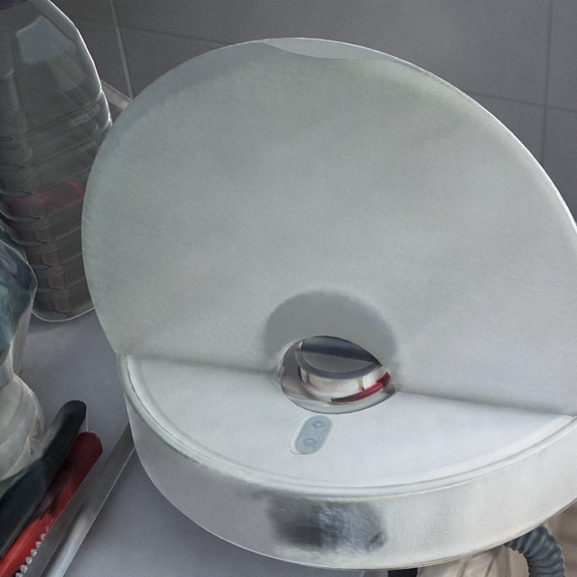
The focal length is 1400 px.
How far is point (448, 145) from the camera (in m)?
0.78
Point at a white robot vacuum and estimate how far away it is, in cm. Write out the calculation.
Position in the image: (412, 270)
Endpoints: (329, 40), (329, 568)
Size in pixels = 568 - 40 = 528 px
Actual size ≈ 31.2 cm
Distance = focal length * actual size / size in pixels = 1400 * 31.2 / 528 = 82.7 cm
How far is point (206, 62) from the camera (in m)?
0.81
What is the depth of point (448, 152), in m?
0.78
